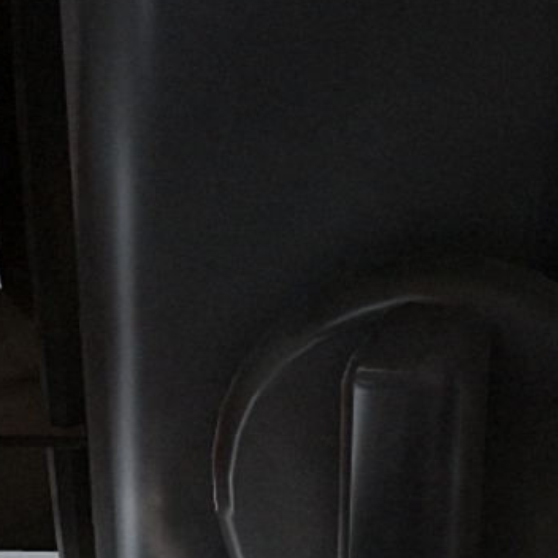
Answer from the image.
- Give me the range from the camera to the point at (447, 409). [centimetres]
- About 10.3 cm.
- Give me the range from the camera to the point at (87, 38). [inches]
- Depth: 5.6 in.
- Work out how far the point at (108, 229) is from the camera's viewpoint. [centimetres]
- Approximately 14.5 cm.
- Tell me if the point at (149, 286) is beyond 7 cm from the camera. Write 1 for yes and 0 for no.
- 1
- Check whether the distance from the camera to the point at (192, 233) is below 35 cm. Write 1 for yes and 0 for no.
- 1
